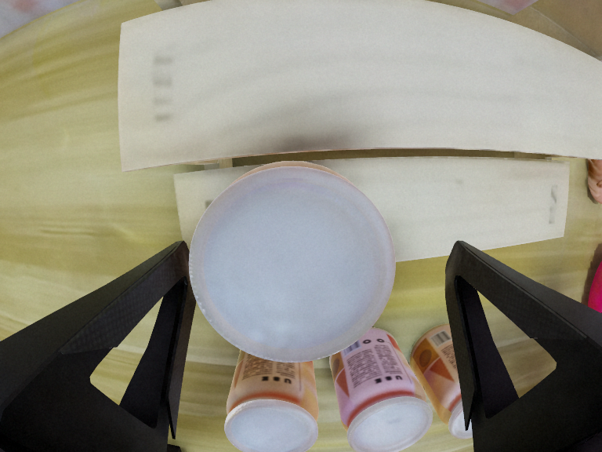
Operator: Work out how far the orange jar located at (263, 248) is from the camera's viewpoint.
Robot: Around 81 mm.
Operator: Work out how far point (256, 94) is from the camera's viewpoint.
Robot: Around 101 mm.
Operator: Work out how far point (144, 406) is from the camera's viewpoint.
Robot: Around 66 mm.
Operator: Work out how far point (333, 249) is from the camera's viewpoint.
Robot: Around 81 mm.
